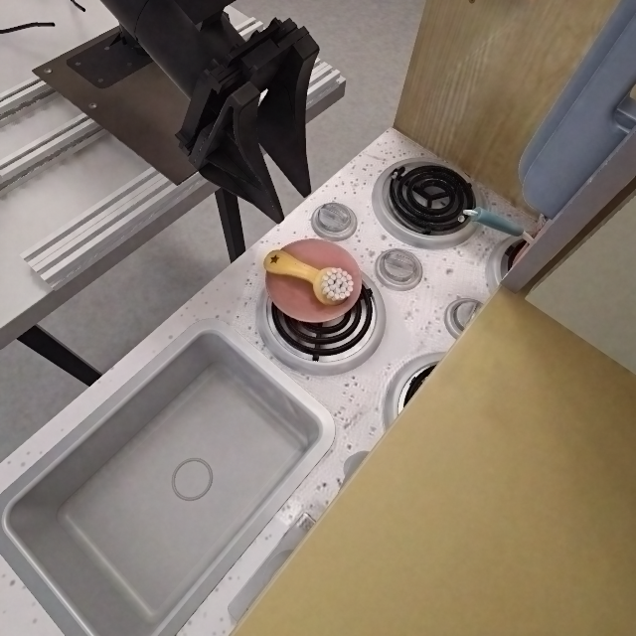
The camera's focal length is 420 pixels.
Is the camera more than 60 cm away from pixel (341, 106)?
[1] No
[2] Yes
2
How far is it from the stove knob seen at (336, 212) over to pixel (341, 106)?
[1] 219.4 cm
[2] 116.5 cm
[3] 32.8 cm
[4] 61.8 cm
2
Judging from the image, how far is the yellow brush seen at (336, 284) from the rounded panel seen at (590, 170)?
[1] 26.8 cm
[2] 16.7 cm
1
